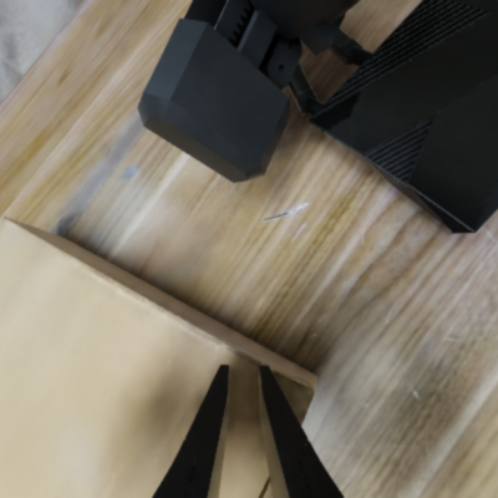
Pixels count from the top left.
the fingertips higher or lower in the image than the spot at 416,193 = Lower
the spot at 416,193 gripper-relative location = Right 0.112 meters, up 0.052 meters, forward 0.091 meters
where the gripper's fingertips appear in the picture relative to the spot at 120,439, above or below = Above
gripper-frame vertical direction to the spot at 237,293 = Down
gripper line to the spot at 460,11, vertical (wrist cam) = Up 0.157 meters
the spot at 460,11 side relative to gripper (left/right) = Right
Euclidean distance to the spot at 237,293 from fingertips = 0.097 meters
